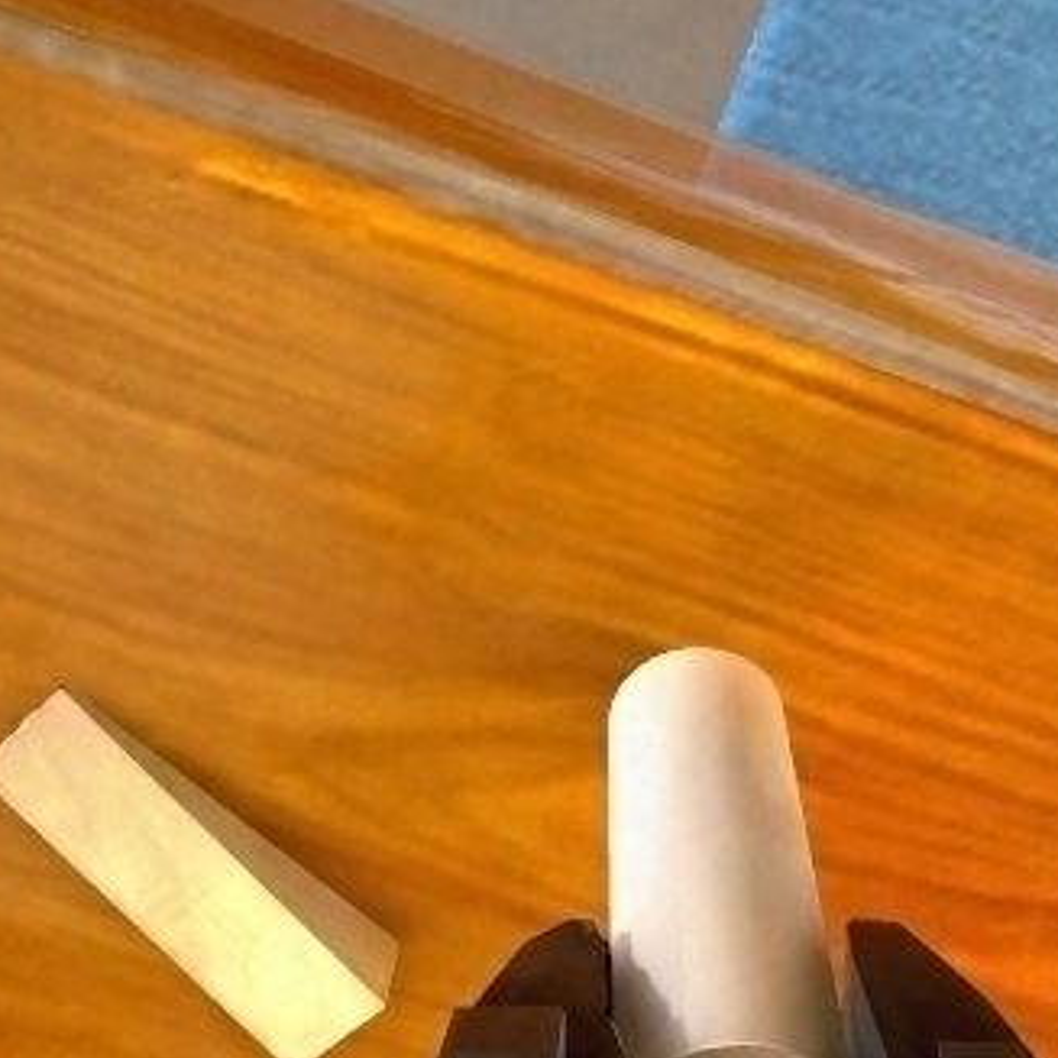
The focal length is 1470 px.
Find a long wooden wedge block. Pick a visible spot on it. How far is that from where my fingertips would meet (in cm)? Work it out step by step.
Where the fingertips would meet: pixel (723, 1017), depth ≈ 19.8 cm
Long wooden wedge block: pixel (140, 842), depth ≈ 29.9 cm
Forward = object depth − fingertip depth = 29.9 − 19.8 = 10.1 cm
Right of the fingertips ≈ -11.3 cm
Down from the fingertips ≈ -0.8 cm
Straight-line distance = √(forward² + right² + down²) = √(10.1² + (-11.3)² + (-0.8)²) = 15.2 cm
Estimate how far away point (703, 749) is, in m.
0.219
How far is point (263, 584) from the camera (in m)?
0.279
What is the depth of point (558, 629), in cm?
28.4
